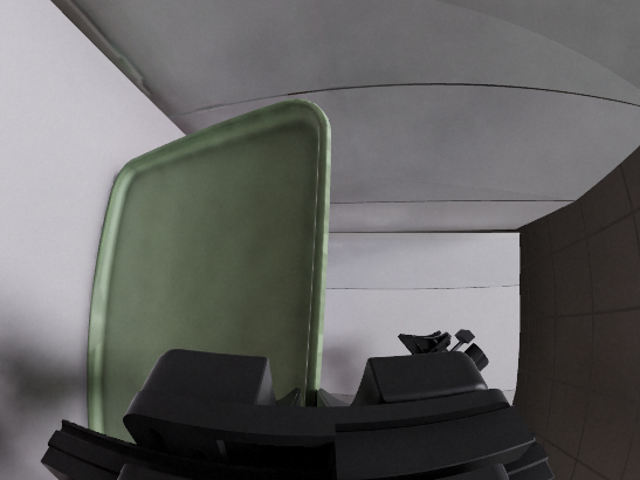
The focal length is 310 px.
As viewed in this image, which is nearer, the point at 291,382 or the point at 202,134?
the point at 291,382

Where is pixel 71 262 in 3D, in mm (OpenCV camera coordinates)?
(-244, 26, 234)

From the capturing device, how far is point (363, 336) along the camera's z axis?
3.545 ft

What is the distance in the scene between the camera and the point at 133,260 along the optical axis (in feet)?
0.824

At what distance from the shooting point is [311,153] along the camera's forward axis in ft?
0.625

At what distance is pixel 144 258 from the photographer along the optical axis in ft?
0.800

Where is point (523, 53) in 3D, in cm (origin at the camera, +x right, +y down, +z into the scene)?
(24.4, -21.3, 26.0)

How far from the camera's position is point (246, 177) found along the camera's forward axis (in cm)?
21.0

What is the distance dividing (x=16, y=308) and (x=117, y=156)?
20.4 cm

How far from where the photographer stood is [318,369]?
0.144 m

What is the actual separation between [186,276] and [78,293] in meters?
0.149

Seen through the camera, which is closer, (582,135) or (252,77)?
(252,77)

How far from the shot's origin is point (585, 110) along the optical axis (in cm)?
32.1

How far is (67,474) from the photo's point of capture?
2.5 centimetres

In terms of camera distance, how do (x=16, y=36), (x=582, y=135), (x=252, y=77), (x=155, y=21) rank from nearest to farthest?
(x=16, y=36)
(x=155, y=21)
(x=252, y=77)
(x=582, y=135)

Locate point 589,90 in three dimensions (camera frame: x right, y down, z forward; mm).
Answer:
(387, -201, 282)

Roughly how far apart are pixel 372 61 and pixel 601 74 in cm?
32.8

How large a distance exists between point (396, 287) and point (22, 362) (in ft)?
3.543

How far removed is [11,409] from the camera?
0.457ft

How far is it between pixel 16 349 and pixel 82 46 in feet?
1.008

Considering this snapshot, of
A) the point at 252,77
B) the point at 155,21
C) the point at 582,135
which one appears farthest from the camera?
the point at 582,135

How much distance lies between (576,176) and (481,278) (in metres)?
0.597

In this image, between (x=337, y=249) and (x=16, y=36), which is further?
(x=337, y=249)
